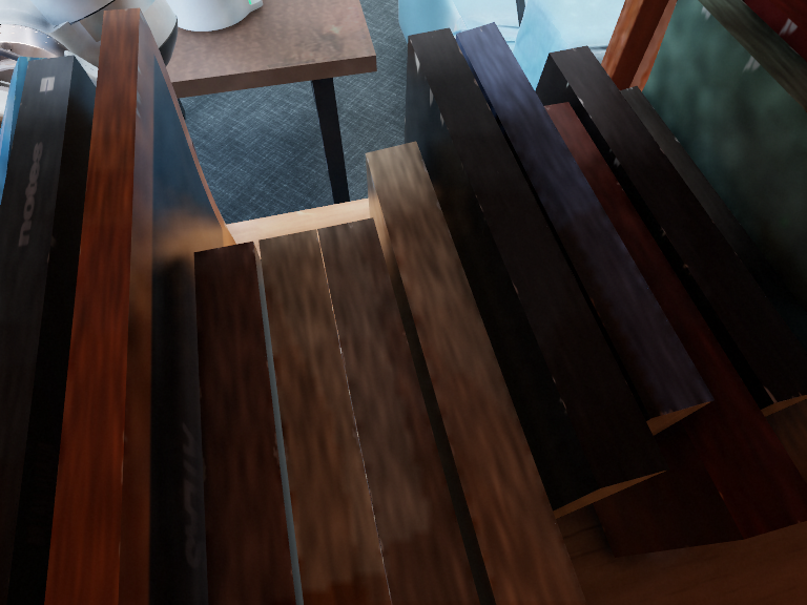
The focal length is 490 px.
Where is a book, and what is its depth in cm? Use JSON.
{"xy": [371, 322], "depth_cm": 18.7}
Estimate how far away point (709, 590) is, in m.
0.231
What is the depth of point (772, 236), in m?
0.227
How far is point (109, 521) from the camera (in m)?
0.103
